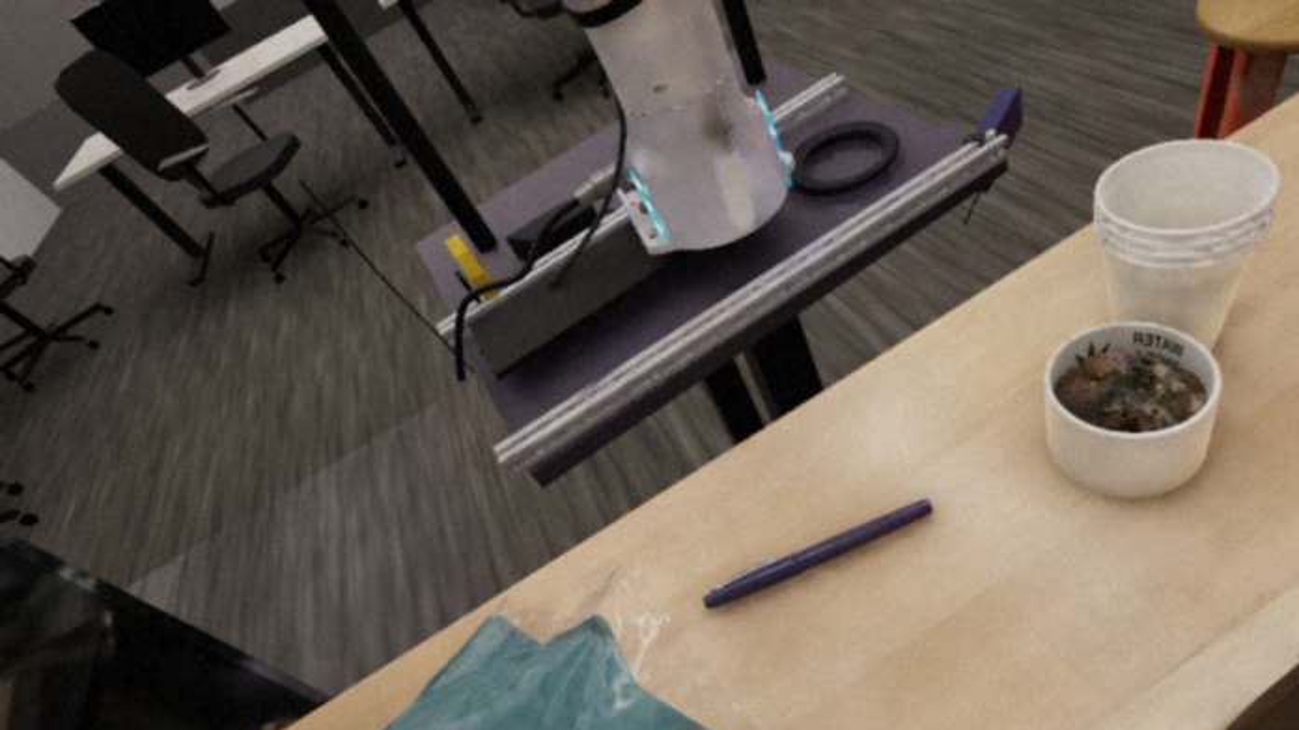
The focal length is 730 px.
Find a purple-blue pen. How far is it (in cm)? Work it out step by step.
Pixel: (738, 590)
Opposite edges: (703, 601), (930, 504)
Span in the image = √((930 − 703)² + (601 − 504)²) = 247 px
Real span ≈ 14.2 cm
Distance from the camera = focal length × real span / span in the image = 730 × 14.2 / 247 = 42.0 cm
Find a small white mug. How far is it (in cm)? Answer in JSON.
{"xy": [1154, 454], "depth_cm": 36.0}
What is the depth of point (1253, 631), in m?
0.332
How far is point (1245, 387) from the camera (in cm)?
41.1
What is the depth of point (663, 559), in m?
0.467
